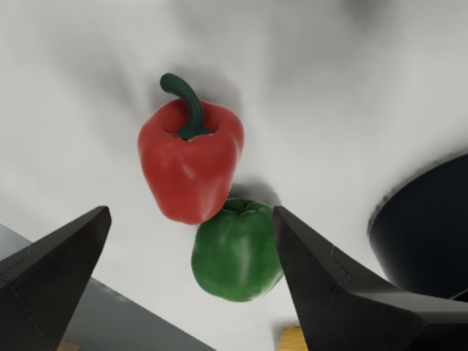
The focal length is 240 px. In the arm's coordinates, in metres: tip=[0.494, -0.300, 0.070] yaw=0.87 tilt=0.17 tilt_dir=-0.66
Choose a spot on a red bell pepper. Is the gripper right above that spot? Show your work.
Red bell pepper: pixel (196, 154)
Spot straight below the gripper: (193, 198)
Error right in the image ≈ 0.002 m
Error up in the image ≈ 0.027 m
Image right, in the arm's axes = (cos(yaw), sin(yaw)) = (cos(0.87), sin(0.87)) = (0.645, 0.764)
Image up, in the arm's axes = (-sin(yaw), cos(yaw)) = (-0.764, 0.645)
Move = error right × image right + error up × image up = 0.002 × (0.645, 0.764) + 0.027 × (-0.764, 0.645) = (-0.019, 0.019) m
Goal = tip + move = (0.494, -0.300) + (-0.019, 0.019) = (0.475, -0.281) m
Distance to move = √((-0.019)² + 0.019²) = 0.027 m
Lined up (within 0.02 m)? 0.027 ≥ 0.02, so no
